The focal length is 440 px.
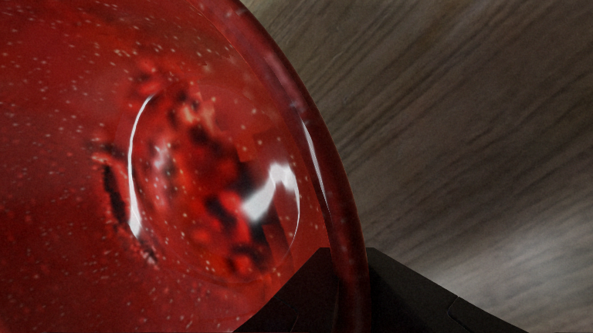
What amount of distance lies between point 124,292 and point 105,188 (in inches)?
1.74

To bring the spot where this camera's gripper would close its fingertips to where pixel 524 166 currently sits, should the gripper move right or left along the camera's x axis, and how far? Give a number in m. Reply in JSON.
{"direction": "right", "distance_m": 0.087}

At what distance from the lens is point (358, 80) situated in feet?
0.764

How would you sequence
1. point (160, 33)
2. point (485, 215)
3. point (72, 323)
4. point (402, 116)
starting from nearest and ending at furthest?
point (160, 33) → point (72, 323) → point (485, 215) → point (402, 116)

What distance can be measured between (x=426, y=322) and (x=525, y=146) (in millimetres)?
150

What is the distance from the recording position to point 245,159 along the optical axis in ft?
0.503

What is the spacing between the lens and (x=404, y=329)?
2.78 inches

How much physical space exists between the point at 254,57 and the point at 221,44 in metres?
0.061

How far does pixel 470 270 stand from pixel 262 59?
0.166 m

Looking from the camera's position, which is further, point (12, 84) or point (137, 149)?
point (137, 149)

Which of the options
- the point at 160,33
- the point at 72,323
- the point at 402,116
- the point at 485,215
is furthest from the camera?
the point at 402,116

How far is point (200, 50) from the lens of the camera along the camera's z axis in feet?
0.479

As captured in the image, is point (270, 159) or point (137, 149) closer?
point (270, 159)

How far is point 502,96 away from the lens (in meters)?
0.192

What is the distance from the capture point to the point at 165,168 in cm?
17.2

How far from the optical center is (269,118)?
146 millimetres

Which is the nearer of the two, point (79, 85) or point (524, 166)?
point (79, 85)

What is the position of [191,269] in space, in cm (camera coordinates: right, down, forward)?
(-4.3, 4.2, 18.1)

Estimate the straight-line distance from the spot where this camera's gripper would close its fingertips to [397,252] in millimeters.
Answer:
123

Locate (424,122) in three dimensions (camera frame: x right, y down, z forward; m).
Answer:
(0.062, -0.021, 0.213)

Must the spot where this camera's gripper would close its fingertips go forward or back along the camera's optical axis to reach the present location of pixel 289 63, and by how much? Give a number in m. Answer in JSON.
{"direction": "back", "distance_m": 0.028}

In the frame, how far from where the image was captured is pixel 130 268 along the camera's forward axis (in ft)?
0.610

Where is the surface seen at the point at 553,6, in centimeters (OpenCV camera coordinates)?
(10.5, -6.6, 18.0)

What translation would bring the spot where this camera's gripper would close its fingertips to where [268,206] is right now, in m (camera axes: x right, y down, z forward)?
(-0.021, -0.011, 0.045)

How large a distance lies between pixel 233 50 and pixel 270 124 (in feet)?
0.087

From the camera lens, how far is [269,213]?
0.506 feet

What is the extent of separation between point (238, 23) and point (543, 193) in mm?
159
